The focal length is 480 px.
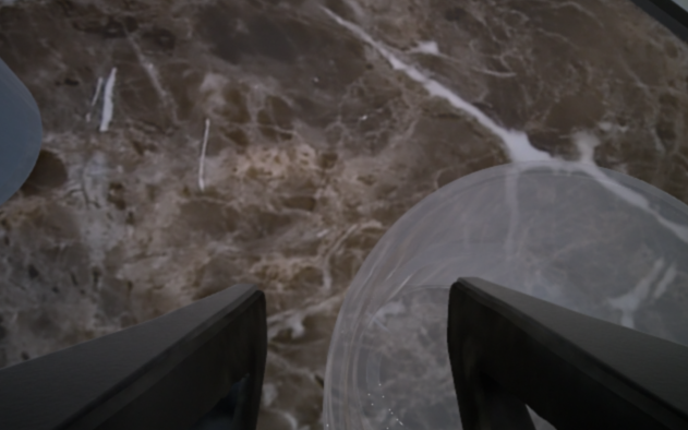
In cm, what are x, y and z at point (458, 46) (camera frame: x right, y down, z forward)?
(4.8, -7.0, 20.0)

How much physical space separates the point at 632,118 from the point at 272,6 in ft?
0.511

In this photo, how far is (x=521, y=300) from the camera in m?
0.065

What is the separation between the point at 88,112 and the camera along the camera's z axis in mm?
179

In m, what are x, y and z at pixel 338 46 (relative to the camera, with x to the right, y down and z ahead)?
(-0.002, -0.068, 0.196)

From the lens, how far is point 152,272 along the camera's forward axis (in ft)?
0.543

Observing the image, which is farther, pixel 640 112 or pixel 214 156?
pixel 640 112

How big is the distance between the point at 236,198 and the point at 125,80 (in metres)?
0.064

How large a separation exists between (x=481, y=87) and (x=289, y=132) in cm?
8.0

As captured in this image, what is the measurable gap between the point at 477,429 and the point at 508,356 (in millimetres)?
21

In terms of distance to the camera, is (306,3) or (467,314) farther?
(306,3)

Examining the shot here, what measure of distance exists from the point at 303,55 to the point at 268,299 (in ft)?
0.320

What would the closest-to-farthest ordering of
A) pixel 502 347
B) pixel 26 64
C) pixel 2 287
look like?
pixel 502 347 → pixel 2 287 → pixel 26 64

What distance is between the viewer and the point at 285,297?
0.548 feet

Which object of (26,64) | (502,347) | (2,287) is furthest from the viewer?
(26,64)

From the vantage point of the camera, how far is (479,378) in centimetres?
7.6

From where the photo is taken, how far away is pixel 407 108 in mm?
191

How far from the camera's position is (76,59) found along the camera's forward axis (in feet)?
0.605

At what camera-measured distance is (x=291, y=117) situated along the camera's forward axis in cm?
18.5

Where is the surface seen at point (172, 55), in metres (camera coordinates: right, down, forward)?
(-0.067, -0.062, 0.188)

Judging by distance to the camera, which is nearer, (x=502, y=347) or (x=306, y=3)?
(x=502, y=347)

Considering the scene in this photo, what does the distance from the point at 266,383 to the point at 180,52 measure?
0.128 meters

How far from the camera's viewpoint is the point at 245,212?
17.4 cm
